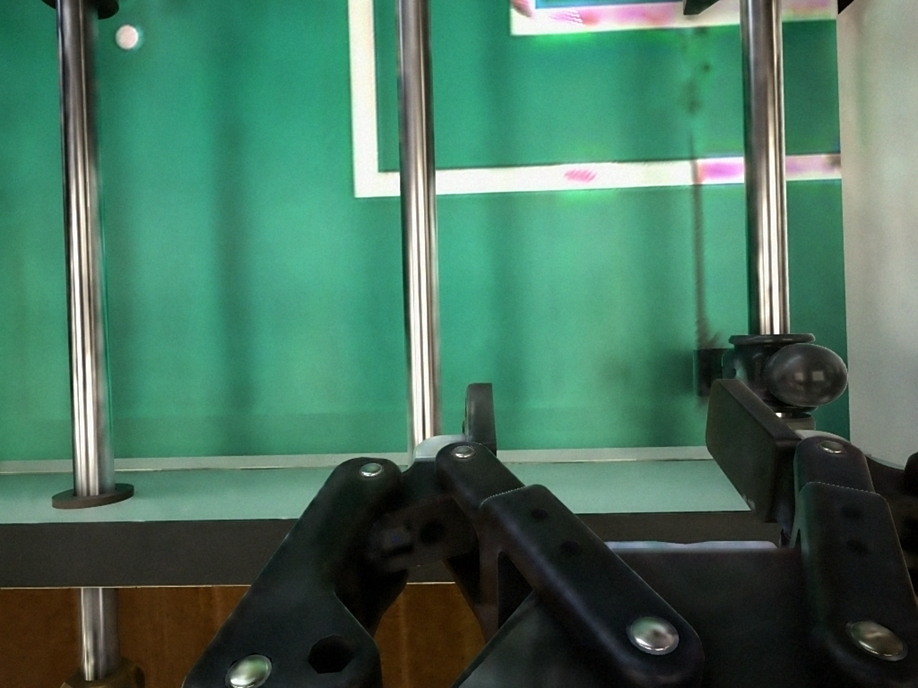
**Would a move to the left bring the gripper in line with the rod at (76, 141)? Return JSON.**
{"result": true}

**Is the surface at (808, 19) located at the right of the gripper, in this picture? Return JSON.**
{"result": true}

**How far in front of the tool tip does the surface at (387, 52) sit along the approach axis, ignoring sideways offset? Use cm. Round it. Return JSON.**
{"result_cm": 21}

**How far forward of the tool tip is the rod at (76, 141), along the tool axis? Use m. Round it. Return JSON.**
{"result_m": 0.11}

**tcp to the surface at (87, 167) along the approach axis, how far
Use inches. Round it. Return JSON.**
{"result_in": 4}

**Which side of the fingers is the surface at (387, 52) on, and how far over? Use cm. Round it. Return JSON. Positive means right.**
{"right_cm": -9}

